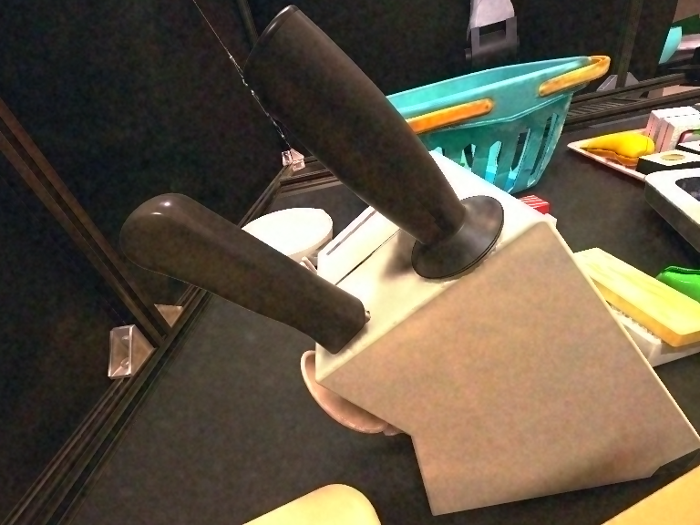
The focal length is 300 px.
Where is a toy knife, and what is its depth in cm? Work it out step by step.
Pixel: (219, 254)
Edge pixels: (130, 214), (360, 329)
Apparent size = sqrt((360 - 130)**2 + (329 - 214)**2) = 257 px
Physical size ~ 5.2 cm
Depth = focal length * physical size / apparent size = 300 * 5.2 / 257 = 6.1 cm
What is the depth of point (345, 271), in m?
0.103
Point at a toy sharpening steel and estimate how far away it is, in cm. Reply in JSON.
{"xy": [278, 72], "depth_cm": 4.5}
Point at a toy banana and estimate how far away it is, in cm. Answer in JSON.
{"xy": [628, 146], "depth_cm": 34.1}
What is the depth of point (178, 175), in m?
0.330
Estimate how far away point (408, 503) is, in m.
0.132
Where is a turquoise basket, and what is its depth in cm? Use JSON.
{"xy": [451, 110], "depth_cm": 25.3}
